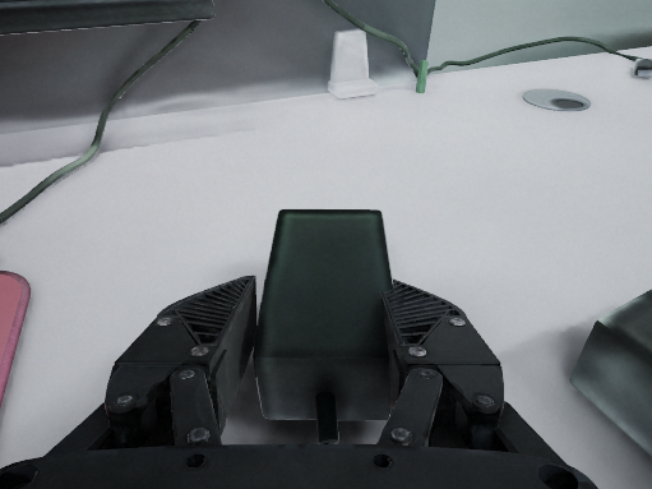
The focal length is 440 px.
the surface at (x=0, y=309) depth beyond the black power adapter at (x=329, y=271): 0.041 m
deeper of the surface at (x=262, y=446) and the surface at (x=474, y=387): the surface at (x=474, y=387)
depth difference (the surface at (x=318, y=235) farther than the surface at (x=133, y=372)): 0.081 m
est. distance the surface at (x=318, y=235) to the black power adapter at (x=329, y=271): 0.024 m
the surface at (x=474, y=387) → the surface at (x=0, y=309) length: 0.217 m
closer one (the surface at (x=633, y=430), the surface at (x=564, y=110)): the surface at (x=633, y=430)
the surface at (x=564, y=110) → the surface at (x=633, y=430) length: 0.352 m
